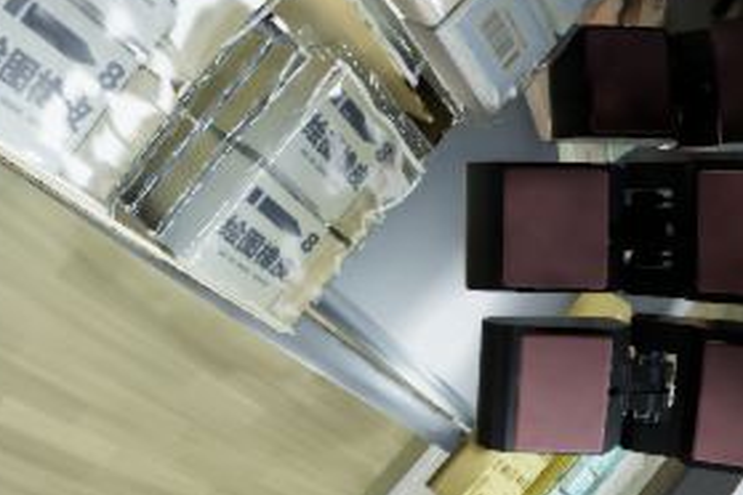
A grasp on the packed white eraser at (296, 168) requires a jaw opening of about 5 cm.
